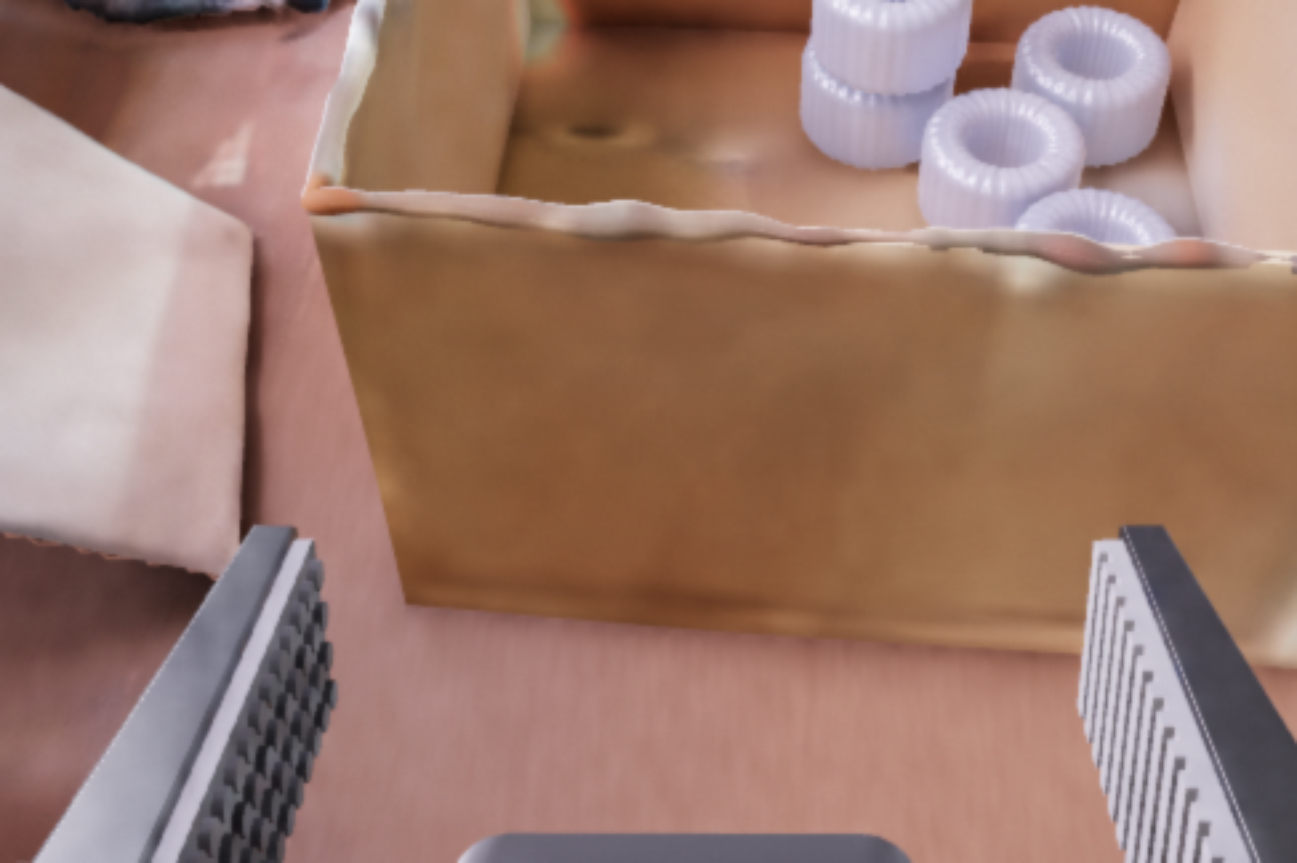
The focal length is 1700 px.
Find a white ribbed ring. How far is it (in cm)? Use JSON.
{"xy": [922, 3], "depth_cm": 67.1}
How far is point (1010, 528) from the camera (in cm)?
53.0
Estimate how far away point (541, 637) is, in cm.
58.2
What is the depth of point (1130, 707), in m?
0.166
